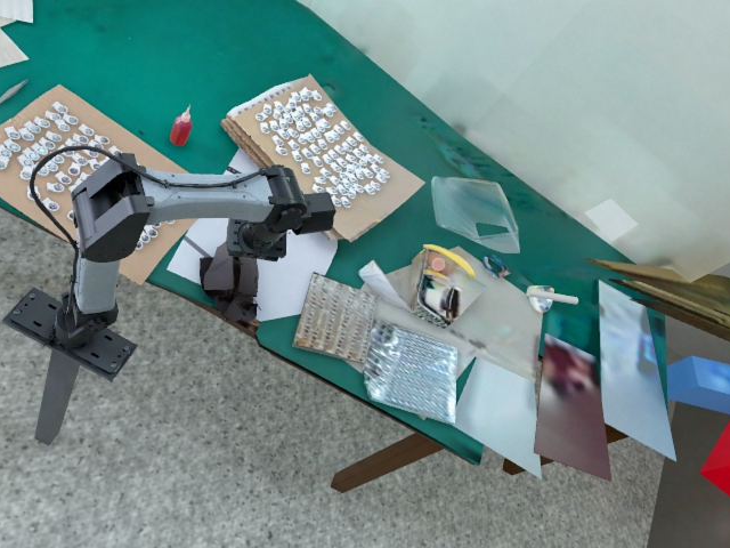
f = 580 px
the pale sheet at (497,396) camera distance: 4.9 ft
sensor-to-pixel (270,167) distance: 2.9 ft
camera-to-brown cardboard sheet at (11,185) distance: 3.7 ft
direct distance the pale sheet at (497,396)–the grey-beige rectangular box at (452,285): 1.0 ft
